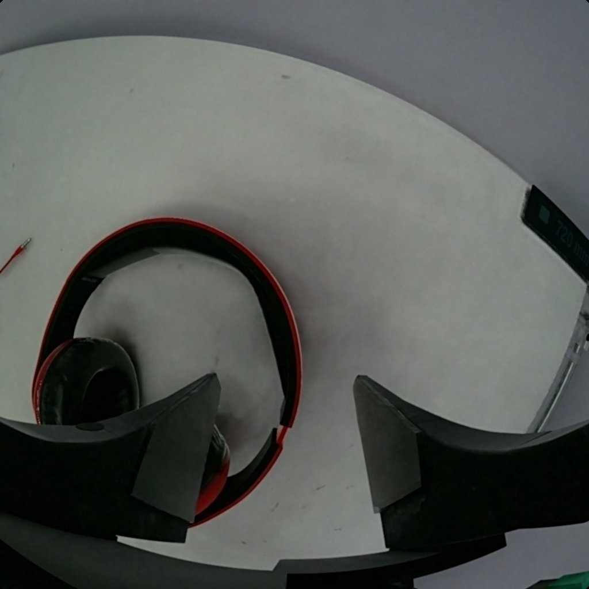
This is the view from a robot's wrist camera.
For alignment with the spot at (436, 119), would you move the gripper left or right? Right.
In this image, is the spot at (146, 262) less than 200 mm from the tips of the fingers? Yes.
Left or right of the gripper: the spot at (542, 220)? Right.
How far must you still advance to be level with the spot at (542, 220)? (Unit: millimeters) 97 mm.
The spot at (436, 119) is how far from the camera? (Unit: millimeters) 168 mm.
